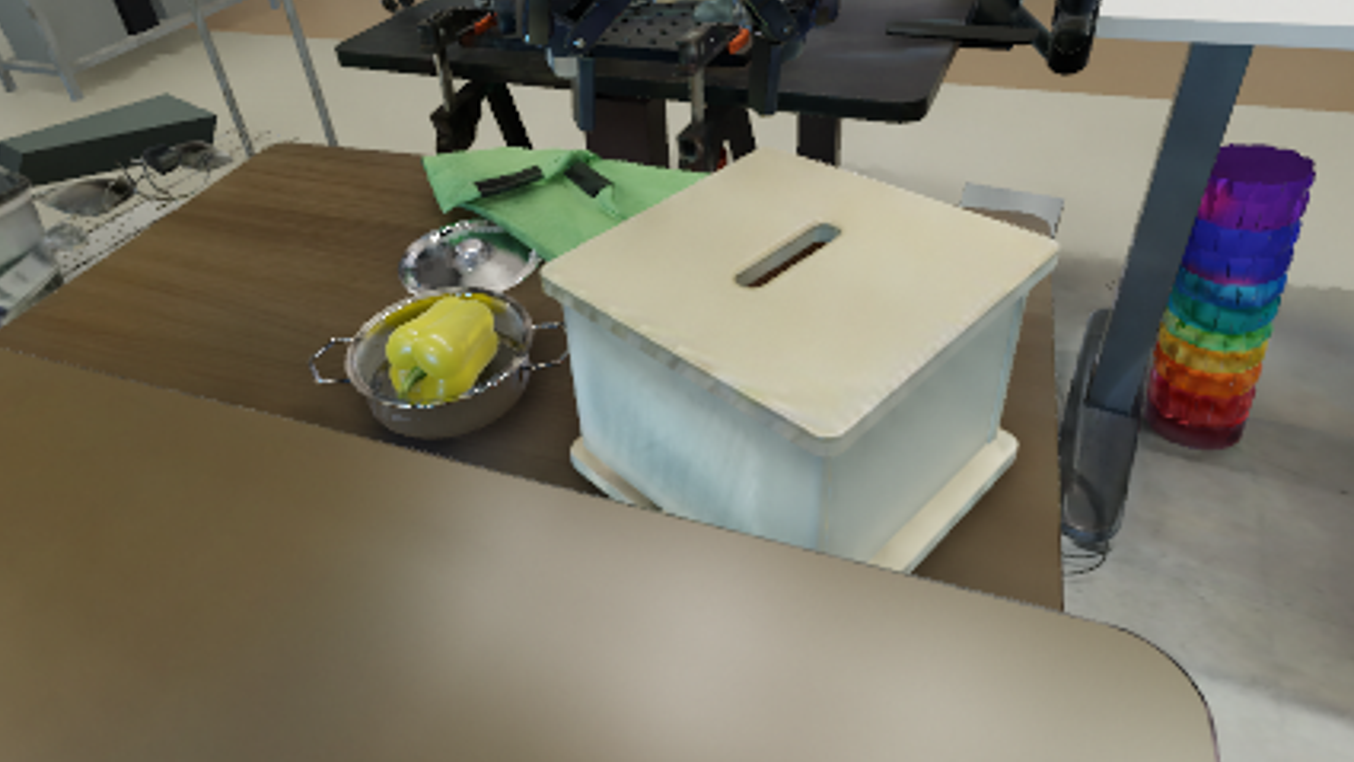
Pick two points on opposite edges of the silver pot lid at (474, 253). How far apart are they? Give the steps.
True size ≈ 9.1 cm
Edges: (402, 257), (535, 251)
Apparent size = √((535 − 402)² + (257 − 251)²) = 133 px
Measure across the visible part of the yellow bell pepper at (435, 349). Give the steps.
True size ≈ 6.1 cm
Edges: (388, 361), (496, 334)
Apparent size = √((496 − 388)² + (361 − 334)²) = 111 px
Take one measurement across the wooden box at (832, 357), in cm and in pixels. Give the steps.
True size ≈ 20.1 cm
Edges: (541, 285), (1002, 400)
Apparent size = √((1002 − 541)² + (400 − 285)²) = 475 px
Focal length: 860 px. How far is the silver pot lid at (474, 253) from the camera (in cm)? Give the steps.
Distance = focal length × true size ÷ apparent size = 860 × 9.1 ÷ 133 = 58.8 cm
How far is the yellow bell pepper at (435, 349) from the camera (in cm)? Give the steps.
Distance = focal length × true size ÷ apparent size = 860 × 6.1 ÷ 111 = 47.3 cm
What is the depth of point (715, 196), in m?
0.394
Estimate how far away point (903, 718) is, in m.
0.176
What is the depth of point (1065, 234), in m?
1.716
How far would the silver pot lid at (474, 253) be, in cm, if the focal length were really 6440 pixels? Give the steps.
Distance = focal length × true size ÷ apparent size = 6440 × 9.1 ÷ 133 = 440.6 cm
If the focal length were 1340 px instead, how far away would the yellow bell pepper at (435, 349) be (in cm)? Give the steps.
Distance = focal length × true size ÷ apparent size = 1340 × 6.1 ÷ 111 = 73.6 cm
